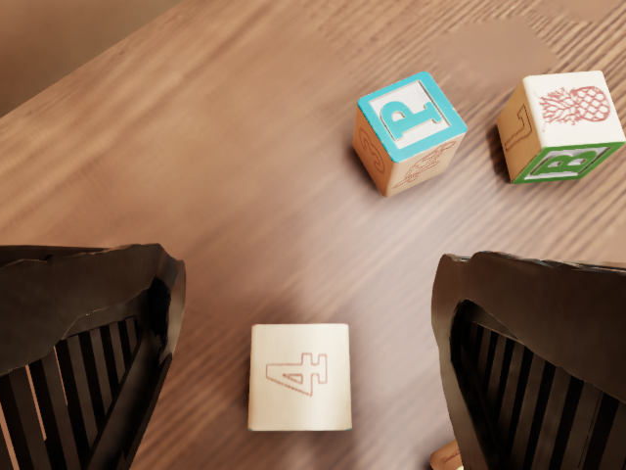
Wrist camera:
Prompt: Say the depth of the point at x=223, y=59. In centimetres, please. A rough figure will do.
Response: 20 centimetres

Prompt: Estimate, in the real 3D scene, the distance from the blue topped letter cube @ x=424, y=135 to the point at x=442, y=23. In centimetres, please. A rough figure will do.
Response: 9 centimetres

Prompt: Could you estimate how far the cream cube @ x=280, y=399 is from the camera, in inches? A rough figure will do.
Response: 5 inches

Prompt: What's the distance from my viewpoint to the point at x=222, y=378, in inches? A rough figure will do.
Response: 6 inches

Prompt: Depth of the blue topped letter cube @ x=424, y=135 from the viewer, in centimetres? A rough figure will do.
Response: 15 centimetres

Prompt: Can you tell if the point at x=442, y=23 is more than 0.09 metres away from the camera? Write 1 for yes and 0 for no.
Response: 1

